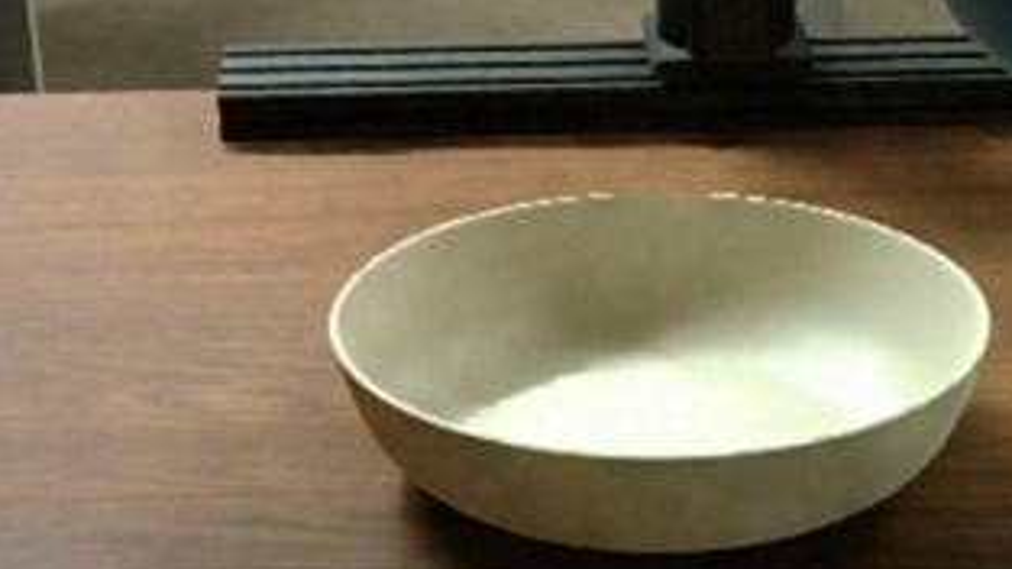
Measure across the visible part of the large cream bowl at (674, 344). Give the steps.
Real size ≈ 19.6 cm
Edge pixels: (342, 373), (975, 373)
Size in the image = 975 - 342 = 633 px
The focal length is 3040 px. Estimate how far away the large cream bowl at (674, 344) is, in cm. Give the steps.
Distance from the camera = focal length · real size / size in the image = 3040 · 19.6 / 633 = 94.1 cm
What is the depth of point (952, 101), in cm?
122.9
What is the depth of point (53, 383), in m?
1.00
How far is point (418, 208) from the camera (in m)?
1.14
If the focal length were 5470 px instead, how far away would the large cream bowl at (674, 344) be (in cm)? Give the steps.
Distance from the camera = focal length · real size / size in the image = 5470 · 19.6 / 633 = 169.4 cm
